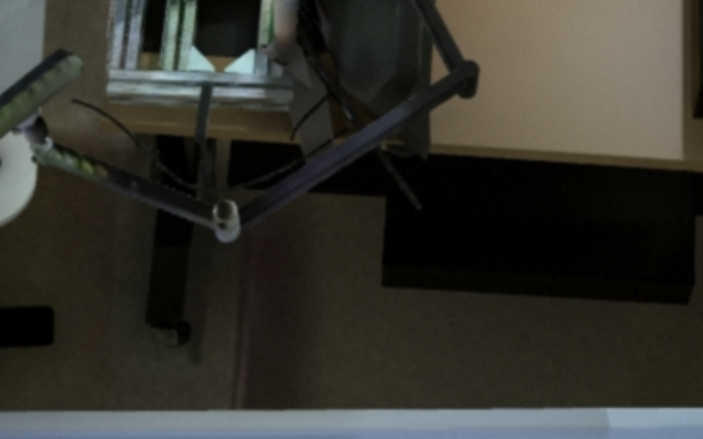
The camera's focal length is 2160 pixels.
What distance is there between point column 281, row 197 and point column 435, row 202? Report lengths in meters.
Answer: approx. 1.06 m
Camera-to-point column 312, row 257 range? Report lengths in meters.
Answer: approx. 3.70 m
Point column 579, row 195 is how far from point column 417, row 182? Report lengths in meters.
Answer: approx. 0.26 m
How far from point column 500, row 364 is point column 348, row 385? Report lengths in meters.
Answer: approx. 0.26 m
